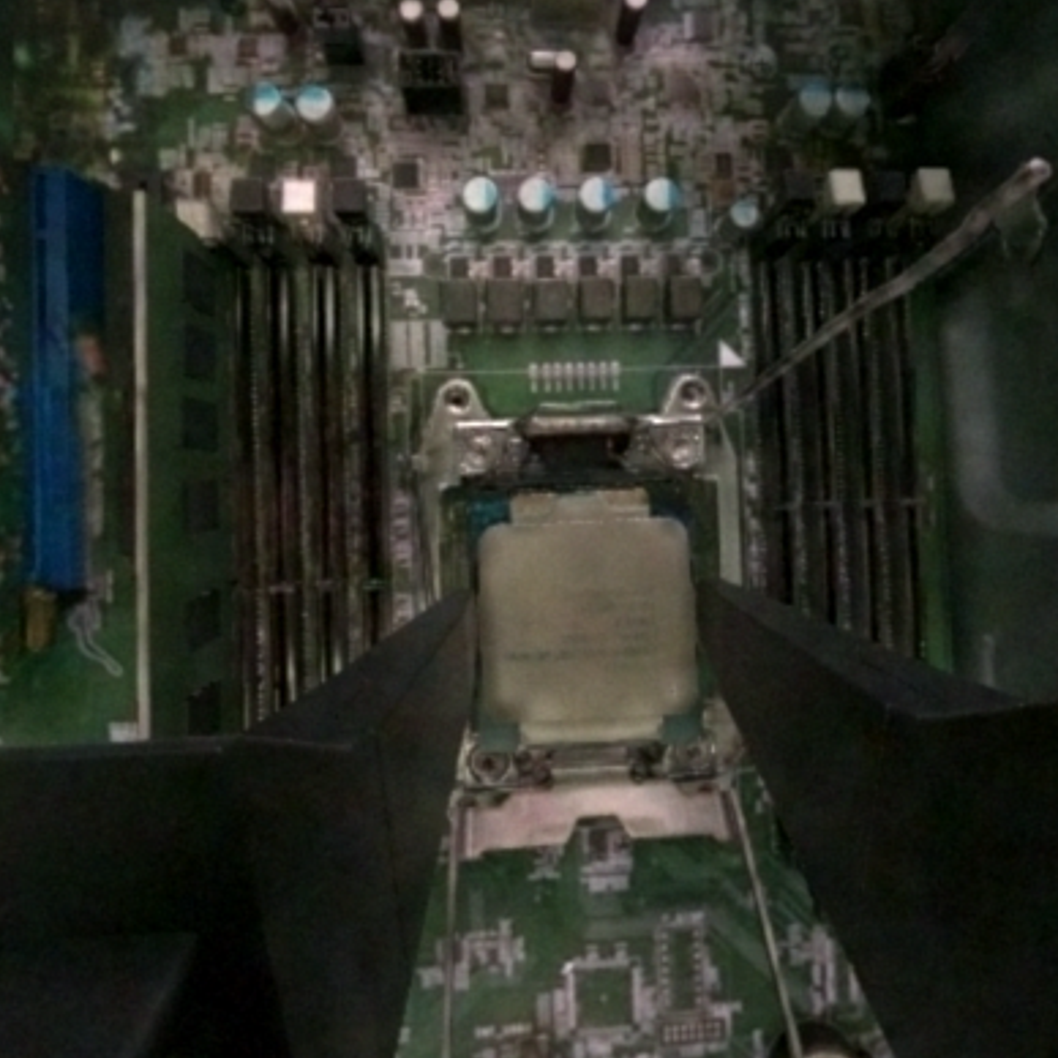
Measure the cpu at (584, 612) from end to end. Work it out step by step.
True size: about 5.2 cm
Opposite edges: (579, 485), (591, 746)
Size in the image = sqrt((591 - 579)^2 + (746 - 485)^2) = 261 px
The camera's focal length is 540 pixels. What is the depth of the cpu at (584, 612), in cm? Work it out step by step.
Distance from the camera = focal length * true size / size in the image = 540 * 5.2 / 261 = 10.8 cm
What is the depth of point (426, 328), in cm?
12.7
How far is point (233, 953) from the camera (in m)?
0.038
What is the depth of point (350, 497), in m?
0.126
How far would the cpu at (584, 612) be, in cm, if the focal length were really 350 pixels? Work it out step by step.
Distance from the camera = focal length * true size / size in the image = 350 * 5.2 / 261 = 7.0 cm
